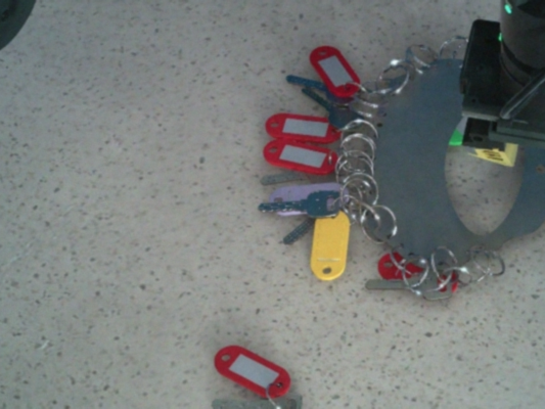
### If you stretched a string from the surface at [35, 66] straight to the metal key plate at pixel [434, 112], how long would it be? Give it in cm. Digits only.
27.2

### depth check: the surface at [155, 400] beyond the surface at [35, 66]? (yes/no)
No.

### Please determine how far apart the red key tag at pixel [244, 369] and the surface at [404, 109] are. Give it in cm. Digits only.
22.2

